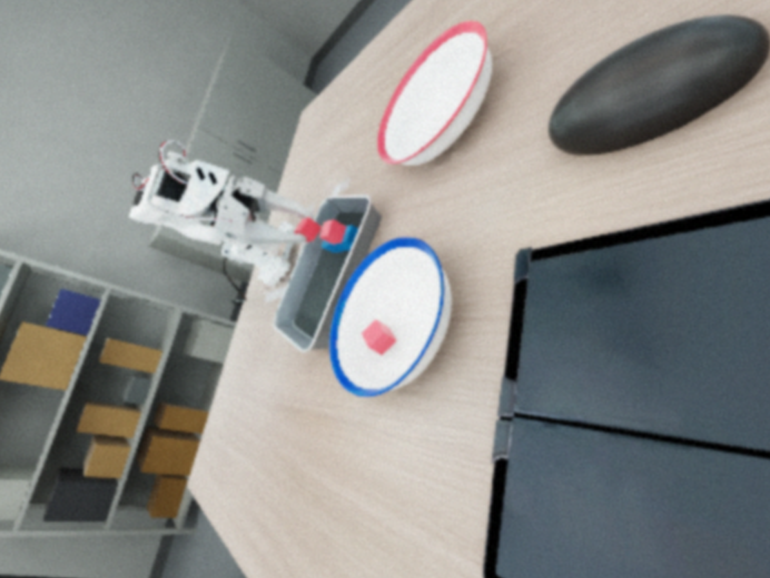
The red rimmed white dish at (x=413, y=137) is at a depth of 423 millimeters.
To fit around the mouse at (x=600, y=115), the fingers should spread 57 millimeters.
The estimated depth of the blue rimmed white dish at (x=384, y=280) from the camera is 371 millimeters.
